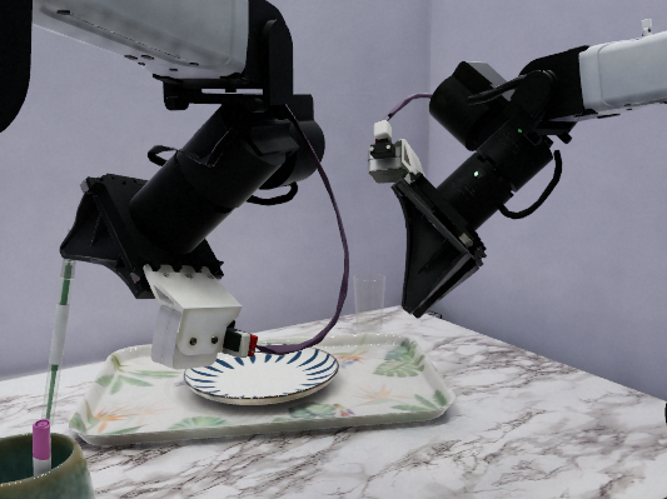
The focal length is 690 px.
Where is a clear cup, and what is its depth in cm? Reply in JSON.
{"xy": [368, 289], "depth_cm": 115.3}
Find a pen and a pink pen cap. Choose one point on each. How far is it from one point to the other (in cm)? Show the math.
Pen: pixel (51, 372), depth ≈ 56.0 cm
Pink pen cap: pixel (39, 432), depth ≈ 52.1 cm
Gap in the image plane ≈ 4.0 cm
Depth gap = 56.0 − 52.1 = 3.9 cm
Total distance = √(gap in the image plane² + depth gap²) = √(4.0² + 3.9²) = 5.6 cm
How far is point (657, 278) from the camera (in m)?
0.977
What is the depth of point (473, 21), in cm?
120.8
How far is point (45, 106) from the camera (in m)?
0.938
